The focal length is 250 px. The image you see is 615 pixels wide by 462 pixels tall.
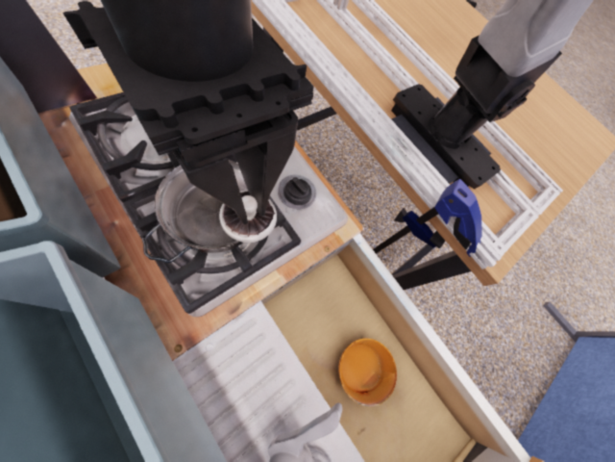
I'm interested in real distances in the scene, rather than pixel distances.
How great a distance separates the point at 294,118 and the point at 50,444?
181 millimetres

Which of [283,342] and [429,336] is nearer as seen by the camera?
[283,342]

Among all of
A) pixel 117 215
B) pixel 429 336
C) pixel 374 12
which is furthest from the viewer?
pixel 374 12

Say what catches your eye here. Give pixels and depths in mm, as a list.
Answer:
- tap lever [281, 449]: 192 mm
- orange cup [356, 370]: 354 mm
- stove knob [300, 193]: 305 mm

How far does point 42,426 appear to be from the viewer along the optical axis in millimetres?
110

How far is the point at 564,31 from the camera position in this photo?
0.750ft

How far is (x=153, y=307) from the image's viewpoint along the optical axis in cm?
25.6

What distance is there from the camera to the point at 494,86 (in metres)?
0.276

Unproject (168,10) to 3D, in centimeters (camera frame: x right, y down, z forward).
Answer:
(-4.6, -7.4, 8.6)

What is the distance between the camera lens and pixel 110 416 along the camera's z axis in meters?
0.149

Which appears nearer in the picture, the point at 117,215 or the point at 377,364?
the point at 117,215

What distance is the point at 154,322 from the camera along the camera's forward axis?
25.1cm

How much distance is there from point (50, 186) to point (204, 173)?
118mm

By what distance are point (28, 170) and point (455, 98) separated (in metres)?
0.446

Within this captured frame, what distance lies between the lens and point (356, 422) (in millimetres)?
337

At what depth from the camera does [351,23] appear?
470 millimetres

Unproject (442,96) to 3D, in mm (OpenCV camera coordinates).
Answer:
(261, -256, 476)

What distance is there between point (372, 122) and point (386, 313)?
28.9 centimetres
